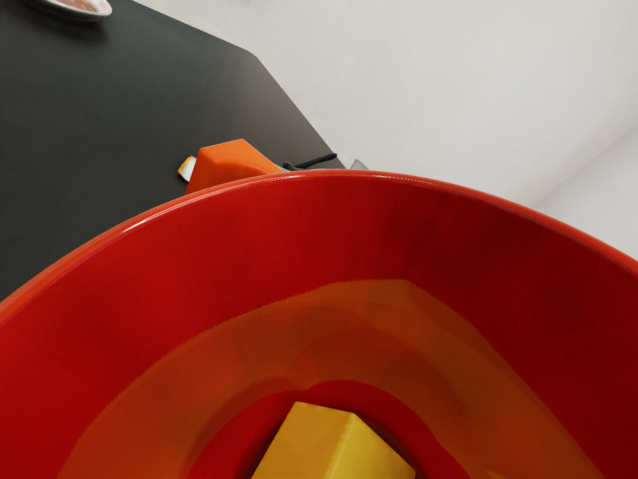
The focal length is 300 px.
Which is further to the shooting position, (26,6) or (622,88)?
(622,88)

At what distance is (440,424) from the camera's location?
87mm

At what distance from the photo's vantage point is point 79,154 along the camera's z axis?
177 mm

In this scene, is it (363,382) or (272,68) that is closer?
(363,382)

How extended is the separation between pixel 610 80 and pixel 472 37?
2.129 ft

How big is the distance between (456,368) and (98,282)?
7.9 centimetres

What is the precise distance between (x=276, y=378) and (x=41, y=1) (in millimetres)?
359

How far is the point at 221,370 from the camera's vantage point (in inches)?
3.06

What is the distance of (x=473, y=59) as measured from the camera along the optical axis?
3.189 feet

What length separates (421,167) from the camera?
1.264 meters

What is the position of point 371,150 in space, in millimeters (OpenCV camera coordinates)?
(203, -341, 1158)

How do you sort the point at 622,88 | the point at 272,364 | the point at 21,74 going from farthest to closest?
the point at 622,88
the point at 21,74
the point at 272,364

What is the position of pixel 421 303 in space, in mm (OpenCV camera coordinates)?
(26, 16, 75)

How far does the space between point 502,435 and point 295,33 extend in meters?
0.984

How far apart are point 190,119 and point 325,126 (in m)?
0.847

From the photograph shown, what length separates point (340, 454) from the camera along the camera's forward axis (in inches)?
3.03

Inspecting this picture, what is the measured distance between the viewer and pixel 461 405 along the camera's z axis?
77 mm

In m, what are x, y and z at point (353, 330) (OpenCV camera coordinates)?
(0.010, 0.027, 0.090)

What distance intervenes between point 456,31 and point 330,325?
111.7cm

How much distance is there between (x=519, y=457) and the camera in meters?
0.061

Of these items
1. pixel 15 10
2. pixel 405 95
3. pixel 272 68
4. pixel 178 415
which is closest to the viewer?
pixel 178 415

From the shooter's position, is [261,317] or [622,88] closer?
[261,317]

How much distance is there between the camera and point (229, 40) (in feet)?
2.671
